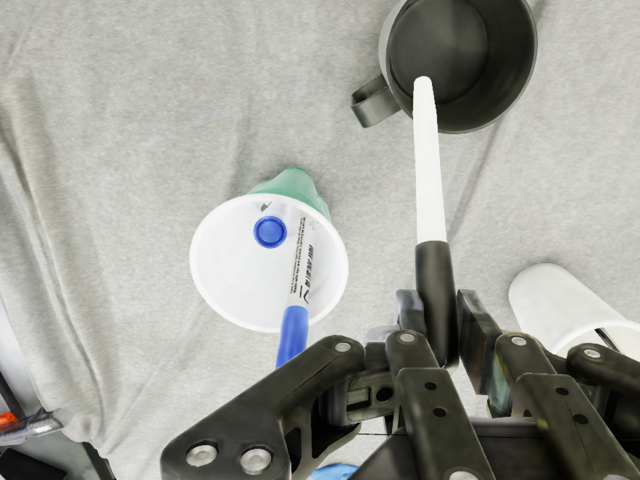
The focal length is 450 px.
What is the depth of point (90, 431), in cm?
49.0
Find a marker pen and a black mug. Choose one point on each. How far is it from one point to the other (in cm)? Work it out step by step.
Marker pen: pixel (300, 264), depth ≈ 32.0 cm
Black mug: pixel (463, 62), depth ≈ 31.0 cm
Gap across the image ≈ 18.1 cm
Depth gap = 32.0 - 31.0 = 1.0 cm
Straight-line distance = sqrt(gap across the image^2 + depth gap^2) = sqrt(18.1^2 + 1.0^2) = 18.1 cm
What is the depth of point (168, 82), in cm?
33.9
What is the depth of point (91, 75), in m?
0.332
